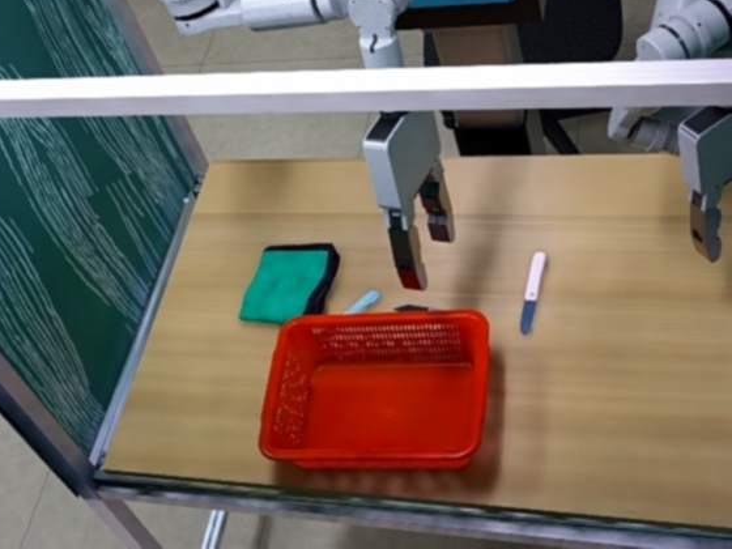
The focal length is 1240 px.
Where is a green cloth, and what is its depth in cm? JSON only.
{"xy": [305, 281], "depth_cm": 222.0}
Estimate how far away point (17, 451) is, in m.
3.156
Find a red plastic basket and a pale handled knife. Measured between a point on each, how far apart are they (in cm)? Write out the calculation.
Red plastic basket: pixel (417, 424), depth ≈ 201.1 cm
Pale handled knife: pixel (532, 280), depth ≈ 211.9 cm
Gap across the image ≈ 30.7 cm
Depth gap = 211.9 - 201.1 = 10.8 cm
Total distance = sqrt(gap across the image^2 + depth gap^2) = sqrt(30.7^2 + 10.8^2) = 32.5 cm
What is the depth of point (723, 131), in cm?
173.6
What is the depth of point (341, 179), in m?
2.400
